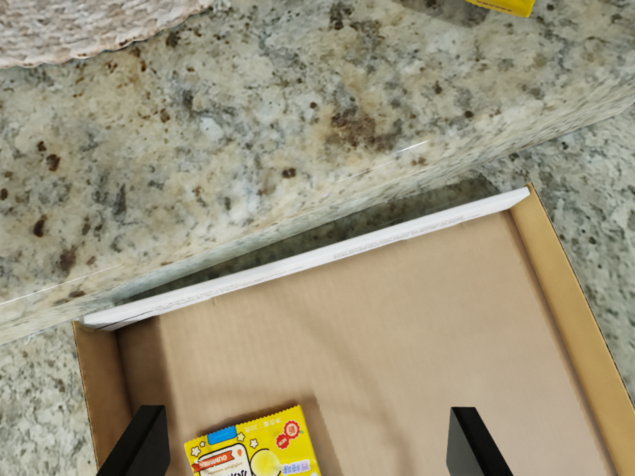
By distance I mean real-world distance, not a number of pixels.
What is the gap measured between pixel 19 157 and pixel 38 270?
0.063 m

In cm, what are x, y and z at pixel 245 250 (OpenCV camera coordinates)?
(-5.4, 1.0, 31.8)

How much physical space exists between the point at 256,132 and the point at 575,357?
0.855 feet

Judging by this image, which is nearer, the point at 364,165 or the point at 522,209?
the point at 364,165

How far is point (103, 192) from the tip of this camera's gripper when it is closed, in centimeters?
15.4

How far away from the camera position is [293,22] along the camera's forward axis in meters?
0.229

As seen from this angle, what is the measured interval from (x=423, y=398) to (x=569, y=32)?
0.787 feet

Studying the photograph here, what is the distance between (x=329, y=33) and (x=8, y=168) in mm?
185

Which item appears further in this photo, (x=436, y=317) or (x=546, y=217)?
(x=436, y=317)

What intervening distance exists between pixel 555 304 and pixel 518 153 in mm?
117

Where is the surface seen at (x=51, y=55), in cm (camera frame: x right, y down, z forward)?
(-14.4, -9.9, 23.0)

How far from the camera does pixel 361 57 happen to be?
0.731 ft

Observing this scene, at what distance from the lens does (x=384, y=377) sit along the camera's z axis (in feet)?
0.992

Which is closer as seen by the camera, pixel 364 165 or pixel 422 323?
pixel 364 165

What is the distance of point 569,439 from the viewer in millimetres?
287

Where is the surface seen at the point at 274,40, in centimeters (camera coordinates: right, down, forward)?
(-2.3, -10.7, 22.8)

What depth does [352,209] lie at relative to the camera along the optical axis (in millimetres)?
315

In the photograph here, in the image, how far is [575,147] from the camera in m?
0.325

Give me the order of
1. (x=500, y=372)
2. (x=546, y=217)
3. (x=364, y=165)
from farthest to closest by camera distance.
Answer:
1. (x=500, y=372)
2. (x=546, y=217)
3. (x=364, y=165)

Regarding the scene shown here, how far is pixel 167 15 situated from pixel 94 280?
0.147 m

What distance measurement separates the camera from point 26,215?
0.219 metres

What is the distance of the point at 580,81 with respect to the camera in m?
0.214

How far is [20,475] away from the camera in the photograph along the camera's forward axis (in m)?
0.308

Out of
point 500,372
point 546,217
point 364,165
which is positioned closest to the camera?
point 364,165

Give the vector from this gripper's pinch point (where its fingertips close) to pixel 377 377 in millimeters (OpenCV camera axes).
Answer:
(46, 42, 158)

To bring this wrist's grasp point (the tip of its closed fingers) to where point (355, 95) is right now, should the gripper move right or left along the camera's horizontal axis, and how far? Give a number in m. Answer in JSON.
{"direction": "right", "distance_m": 0.023}

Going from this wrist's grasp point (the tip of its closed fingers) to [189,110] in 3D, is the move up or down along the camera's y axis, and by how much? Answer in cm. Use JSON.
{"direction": "up", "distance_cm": 12.6}
